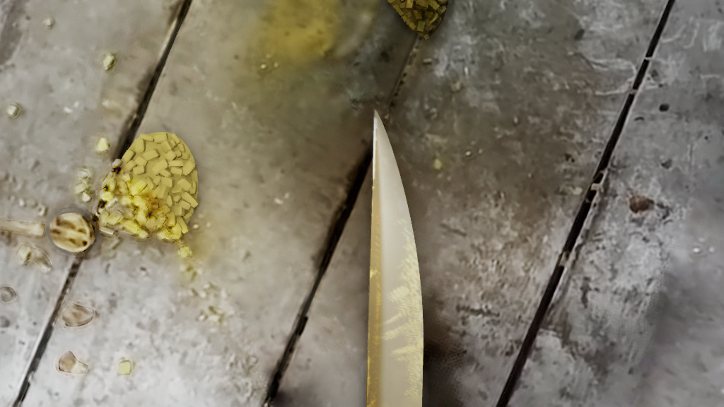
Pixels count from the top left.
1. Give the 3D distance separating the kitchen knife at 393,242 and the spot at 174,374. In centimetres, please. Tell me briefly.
Approximately 10.2 cm.
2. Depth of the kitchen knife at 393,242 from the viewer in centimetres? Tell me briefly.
23.5 cm or so.
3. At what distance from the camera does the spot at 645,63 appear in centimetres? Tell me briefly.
Looks like 23.9 cm.
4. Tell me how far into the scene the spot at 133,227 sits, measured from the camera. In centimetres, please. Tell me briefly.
Around 23.4 cm.
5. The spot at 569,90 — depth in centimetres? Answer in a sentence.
I'd say 23.8 cm.
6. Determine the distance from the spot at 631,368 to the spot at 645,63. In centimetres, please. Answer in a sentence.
I'd say 12.1 cm.
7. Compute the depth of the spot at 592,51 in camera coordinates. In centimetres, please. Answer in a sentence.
I'd say 23.8 cm.
